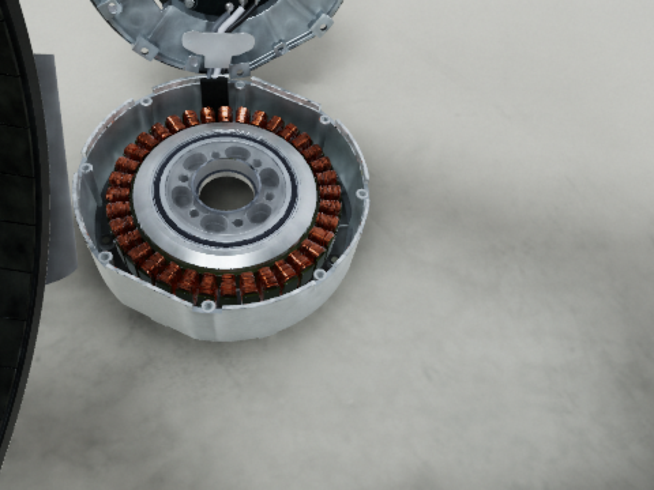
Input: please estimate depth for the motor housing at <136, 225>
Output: Roughly 17.6 cm
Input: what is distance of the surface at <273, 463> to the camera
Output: Roughly 16.5 cm
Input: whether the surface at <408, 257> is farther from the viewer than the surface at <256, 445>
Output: Yes
